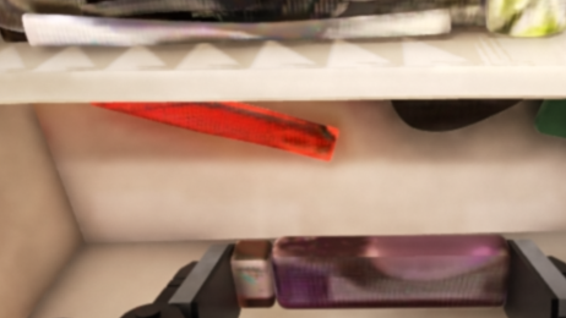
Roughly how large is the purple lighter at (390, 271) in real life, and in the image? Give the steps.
Real size ≈ 7.6 cm
Edges: (232, 273), (510, 271)
Size in the image = √((510 − 232)² + (273 − 271)²) = 278 px
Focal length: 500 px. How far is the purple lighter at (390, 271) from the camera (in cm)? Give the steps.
Distance = focal length × real size ÷ size in the image = 500 × 7.6 ÷ 278 = 13.7 cm
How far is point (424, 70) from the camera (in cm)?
12.9
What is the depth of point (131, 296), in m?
0.191
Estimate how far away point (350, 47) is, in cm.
14.5
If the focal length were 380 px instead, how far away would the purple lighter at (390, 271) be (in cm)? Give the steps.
Distance = focal length × real size ÷ size in the image = 380 × 7.6 ÷ 278 = 10.4 cm
